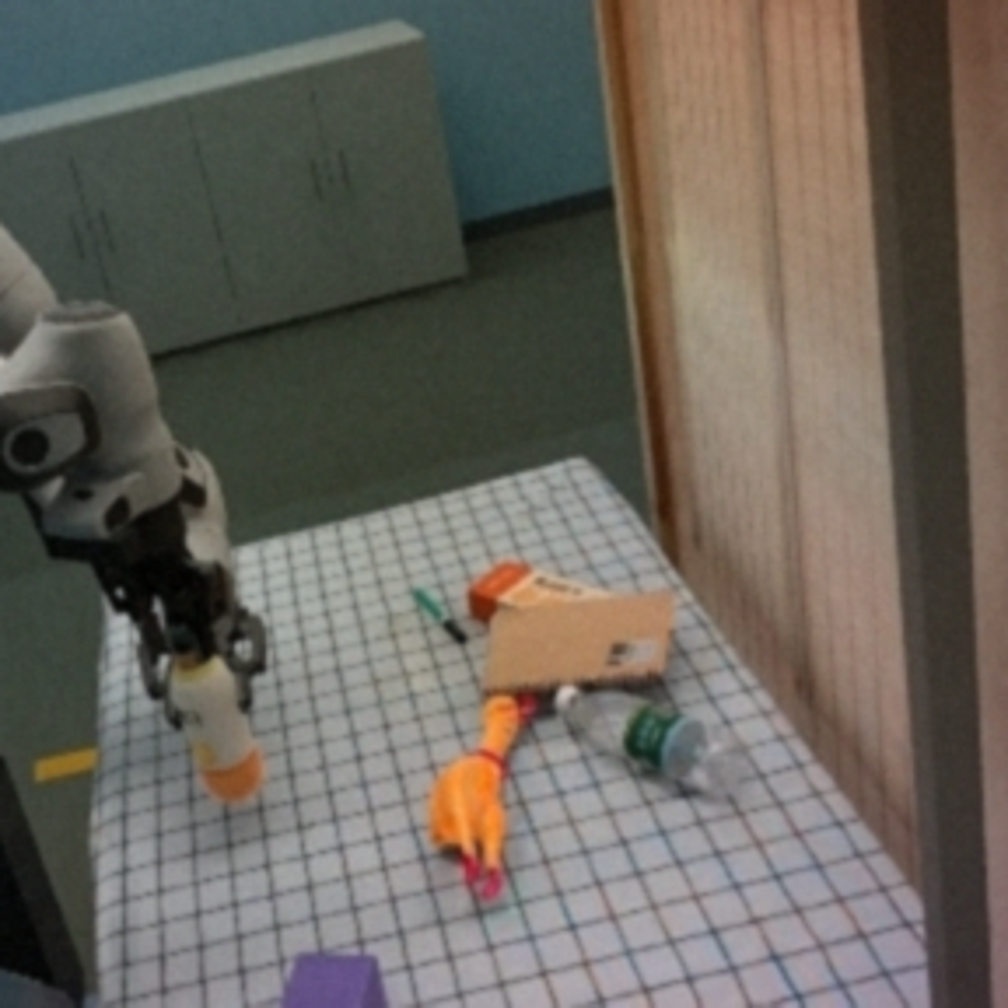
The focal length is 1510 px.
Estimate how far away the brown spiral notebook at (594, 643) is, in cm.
167.6
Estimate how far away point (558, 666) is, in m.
1.667
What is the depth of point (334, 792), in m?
1.626
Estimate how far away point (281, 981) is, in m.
1.390
